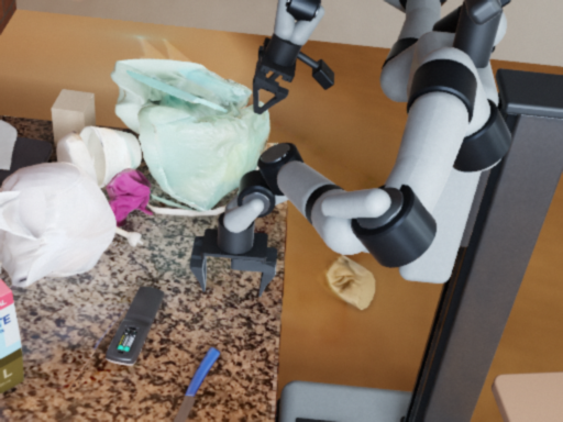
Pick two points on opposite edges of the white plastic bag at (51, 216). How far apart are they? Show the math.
Real size: about 20.9 cm
Edges: (39, 163), (66, 276)
Size in pixels = sqrt((66 - 39)^2 + (276 - 163)^2) = 116 px
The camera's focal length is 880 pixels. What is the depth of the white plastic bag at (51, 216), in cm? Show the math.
Distance = focal length * real size / size in pixels = 880 * 20.9 / 116 = 158.6 cm
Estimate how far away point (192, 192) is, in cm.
173.1
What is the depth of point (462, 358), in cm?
171.7
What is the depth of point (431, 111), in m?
1.114
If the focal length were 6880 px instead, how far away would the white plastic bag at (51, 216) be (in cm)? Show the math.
Distance = focal length * real size / size in pixels = 6880 * 20.9 / 116 = 1239.6 cm
